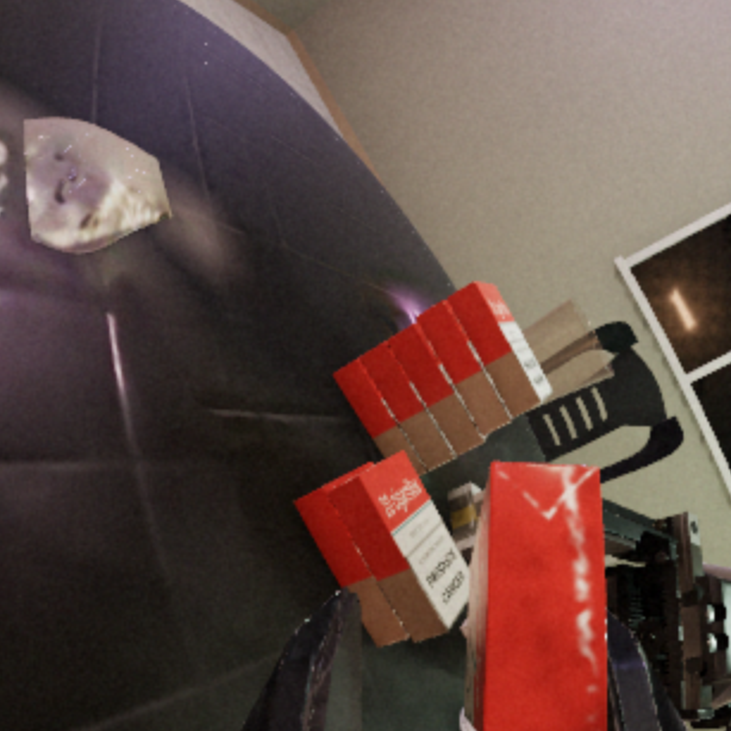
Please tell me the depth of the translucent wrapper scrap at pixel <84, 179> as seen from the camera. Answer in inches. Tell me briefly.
About 10.2 in from the camera.
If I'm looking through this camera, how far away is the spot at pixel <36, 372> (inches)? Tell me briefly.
Around 7.8 in.
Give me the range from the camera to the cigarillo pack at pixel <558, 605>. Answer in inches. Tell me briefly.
Roughly 3.5 in from the viewpoint.
